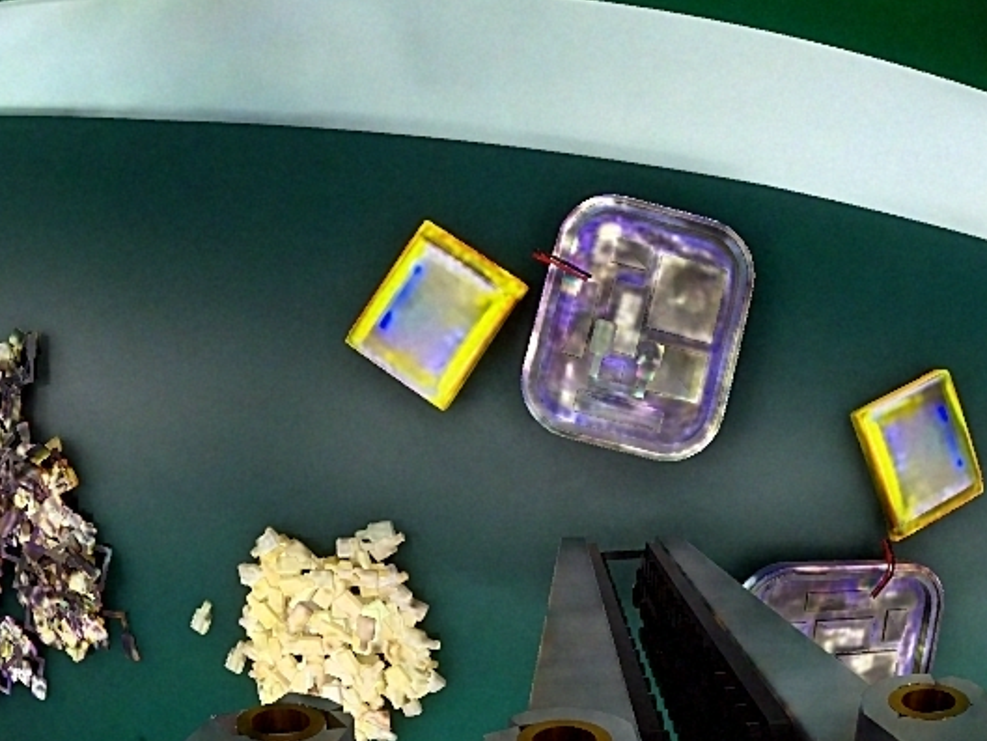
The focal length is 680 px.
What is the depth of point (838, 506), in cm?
13.9
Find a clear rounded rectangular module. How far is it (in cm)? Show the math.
Location: (667, 275)
Edge pixels: (600, 445), (660, 205)
Apparent span = sqrt((660 - 600)^2 + (445 - 205)^2) = 247 px
Real span: about 5.0 cm
Depth = focal length * real span / apparent span = 680 * 5.0 / 247 = 13.8 cm
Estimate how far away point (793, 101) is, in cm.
14.6
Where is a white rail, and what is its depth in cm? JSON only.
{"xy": [896, 137], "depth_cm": 14.5}
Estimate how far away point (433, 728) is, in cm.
13.7
